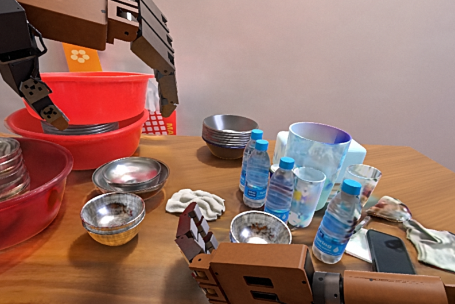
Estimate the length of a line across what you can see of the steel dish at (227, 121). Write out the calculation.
True span ≈ 19.8 cm
Edges: (203, 124), (258, 124)
Apparent span = 258 − 203 = 55 px
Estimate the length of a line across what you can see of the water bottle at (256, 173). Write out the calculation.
True span ≈ 17.6 cm
Edges: (253, 207), (261, 139)
Apparent span = √((261 − 253)² + (207 − 139)²) = 68 px
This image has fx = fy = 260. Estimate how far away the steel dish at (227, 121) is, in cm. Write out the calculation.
Depth = focal length × true span / apparent span = 260 × 19.8 / 55 = 93.6 cm
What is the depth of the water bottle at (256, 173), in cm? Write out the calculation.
Depth = focal length × true span / apparent span = 260 × 17.6 / 68 = 67.3 cm
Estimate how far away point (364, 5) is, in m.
1.246
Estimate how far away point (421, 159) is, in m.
1.063
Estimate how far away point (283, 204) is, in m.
0.561
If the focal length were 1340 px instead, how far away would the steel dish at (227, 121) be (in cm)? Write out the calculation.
Depth = focal length × true span / apparent span = 1340 × 19.8 / 55 = 482.4 cm
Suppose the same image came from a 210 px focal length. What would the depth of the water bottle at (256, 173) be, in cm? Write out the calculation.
Depth = focal length × true span / apparent span = 210 × 17.6 / 68 = 54.4 cm
